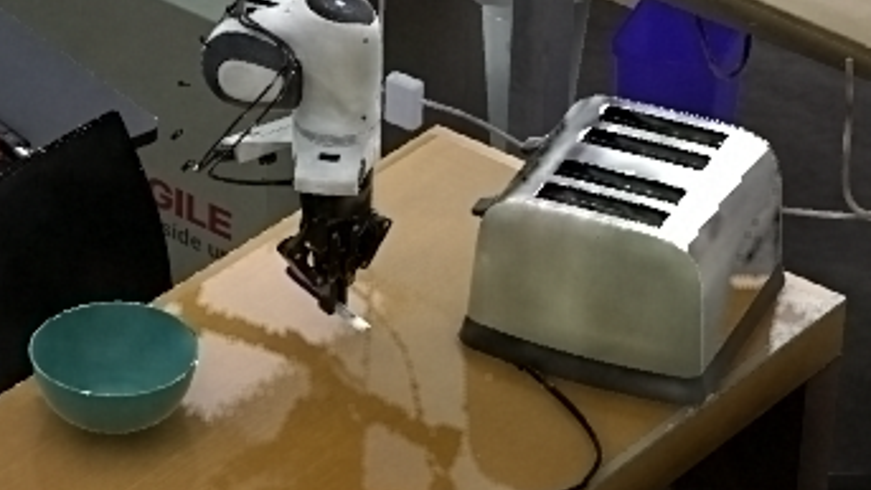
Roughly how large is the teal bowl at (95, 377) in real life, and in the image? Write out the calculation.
Actual span ≈ 16.0 cm
Edges: (33, 368), (194, 368)
Span in pixels = 194 - 33 = 161 px
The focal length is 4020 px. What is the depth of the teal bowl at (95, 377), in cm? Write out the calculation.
Depth = focal length × actual span / span in pixels = 4020 × 16.0 / 161 = 399.5 cm
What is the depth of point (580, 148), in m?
4.160
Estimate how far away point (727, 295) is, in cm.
409.5
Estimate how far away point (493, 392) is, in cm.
408.6
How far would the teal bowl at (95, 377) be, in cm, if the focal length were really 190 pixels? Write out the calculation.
Depth = focal length × actual span / span in pixels = 190 × 16.0 / 161 = 18.9 cm
